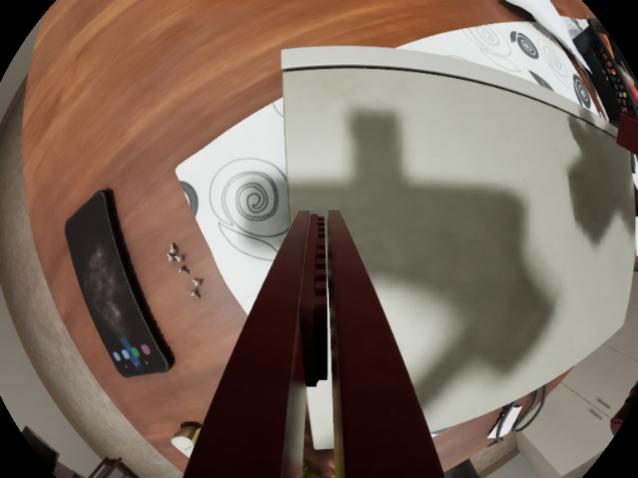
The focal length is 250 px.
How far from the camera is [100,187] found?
161 mm

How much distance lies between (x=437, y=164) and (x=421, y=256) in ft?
0.16

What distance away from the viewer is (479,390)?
126 millimetres

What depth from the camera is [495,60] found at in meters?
0.15

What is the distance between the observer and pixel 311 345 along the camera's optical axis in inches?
1.37

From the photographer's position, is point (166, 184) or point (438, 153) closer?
point (438, 153)

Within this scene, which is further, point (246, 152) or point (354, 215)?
point (246, 152)

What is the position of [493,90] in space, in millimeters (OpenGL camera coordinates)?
(116, 99, -112)

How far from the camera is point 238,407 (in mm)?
18

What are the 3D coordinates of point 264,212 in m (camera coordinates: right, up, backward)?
(-0.036, 0.018, -0.160)

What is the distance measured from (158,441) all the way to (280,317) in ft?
1.13

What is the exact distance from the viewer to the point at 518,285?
12.1 centimetres

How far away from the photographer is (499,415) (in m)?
0.18

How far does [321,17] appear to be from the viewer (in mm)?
151

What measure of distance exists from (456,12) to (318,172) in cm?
25.2

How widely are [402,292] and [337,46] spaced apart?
144 millimetres

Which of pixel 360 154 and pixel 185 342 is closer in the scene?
pixel 360 154
